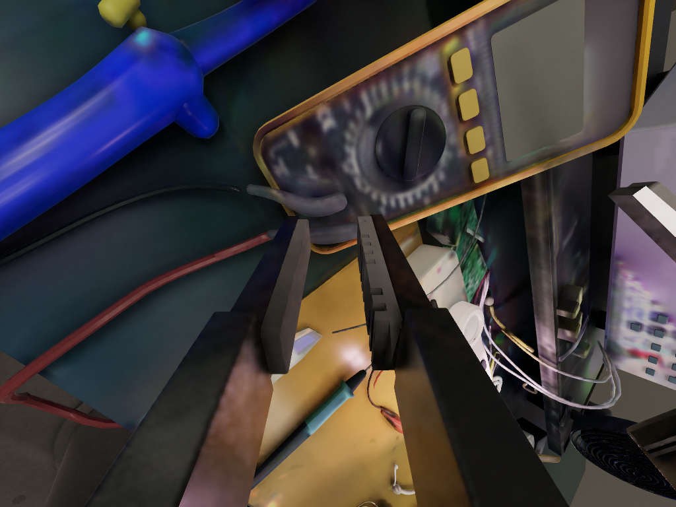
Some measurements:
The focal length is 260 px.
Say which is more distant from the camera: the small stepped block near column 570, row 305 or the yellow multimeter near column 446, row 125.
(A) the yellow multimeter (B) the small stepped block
(B)

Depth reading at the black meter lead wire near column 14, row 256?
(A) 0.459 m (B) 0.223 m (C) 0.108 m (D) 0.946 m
(C)

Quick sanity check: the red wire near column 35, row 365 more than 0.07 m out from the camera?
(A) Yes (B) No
(A)

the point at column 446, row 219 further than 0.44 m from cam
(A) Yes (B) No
(B)

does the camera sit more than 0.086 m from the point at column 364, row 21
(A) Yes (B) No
(A)

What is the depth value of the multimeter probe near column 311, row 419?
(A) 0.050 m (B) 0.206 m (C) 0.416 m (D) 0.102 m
(B)

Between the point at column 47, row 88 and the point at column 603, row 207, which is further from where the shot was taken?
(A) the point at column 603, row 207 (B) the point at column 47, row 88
(A)

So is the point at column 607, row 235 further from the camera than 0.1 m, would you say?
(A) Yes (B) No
(A)

